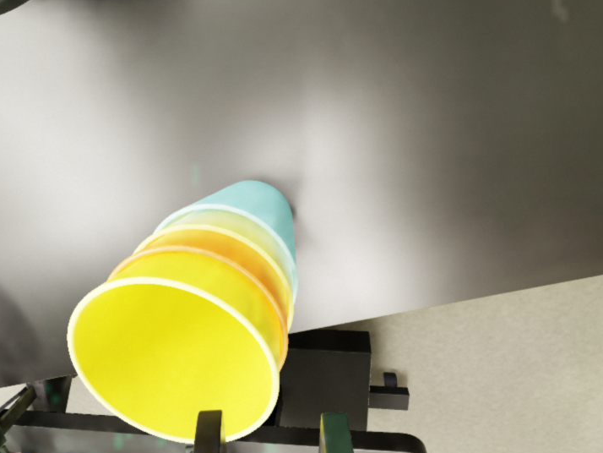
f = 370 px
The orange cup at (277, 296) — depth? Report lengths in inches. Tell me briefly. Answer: Looks like 5.5 inches.
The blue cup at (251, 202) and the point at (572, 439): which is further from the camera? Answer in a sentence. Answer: The point at (572, 439) is the farther one.
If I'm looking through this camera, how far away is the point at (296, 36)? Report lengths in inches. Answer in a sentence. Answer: The camera is 8.3 inches from the point at (296, 36).
